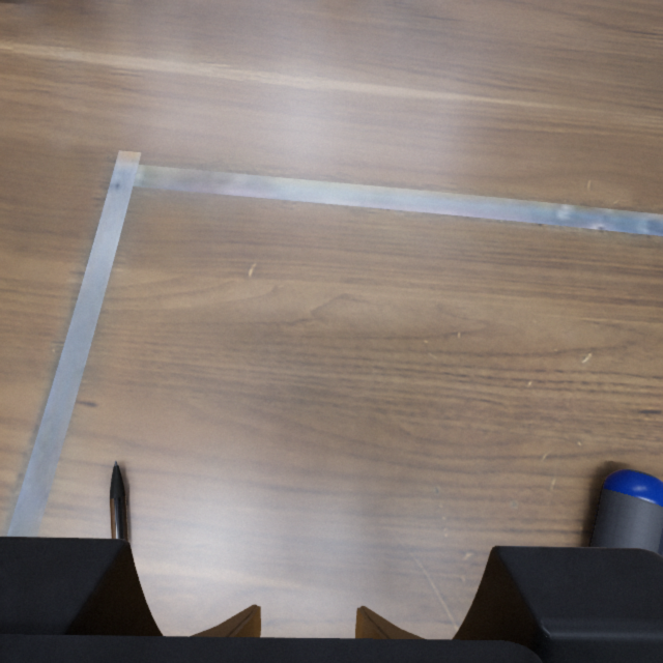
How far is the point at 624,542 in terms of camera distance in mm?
220

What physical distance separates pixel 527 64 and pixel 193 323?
1.095ft

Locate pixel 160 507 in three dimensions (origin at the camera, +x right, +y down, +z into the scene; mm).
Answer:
(-97, 99, 243)

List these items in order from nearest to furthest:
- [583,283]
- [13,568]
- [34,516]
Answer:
[13,568]
[34,516]
[583,283]

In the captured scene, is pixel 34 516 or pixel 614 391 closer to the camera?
pixel 34 516

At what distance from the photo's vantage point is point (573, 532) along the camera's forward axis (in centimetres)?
24.8

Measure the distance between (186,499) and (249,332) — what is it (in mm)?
104

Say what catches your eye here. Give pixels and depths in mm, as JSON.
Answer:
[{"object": "dark pen", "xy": [119, 492], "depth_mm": 237}]

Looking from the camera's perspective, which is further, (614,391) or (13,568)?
(614,391)

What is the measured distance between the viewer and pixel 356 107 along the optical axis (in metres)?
0.330

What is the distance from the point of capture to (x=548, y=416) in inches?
10.52

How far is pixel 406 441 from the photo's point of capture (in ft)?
0.851

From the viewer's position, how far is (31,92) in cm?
32.1

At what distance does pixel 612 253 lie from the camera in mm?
303

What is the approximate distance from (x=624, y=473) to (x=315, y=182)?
0.860 ft

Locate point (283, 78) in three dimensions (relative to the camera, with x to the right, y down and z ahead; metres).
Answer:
(-0.037, -0.197, 0.335)

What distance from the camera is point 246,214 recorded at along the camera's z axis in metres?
0.299

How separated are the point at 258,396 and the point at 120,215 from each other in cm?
15.8
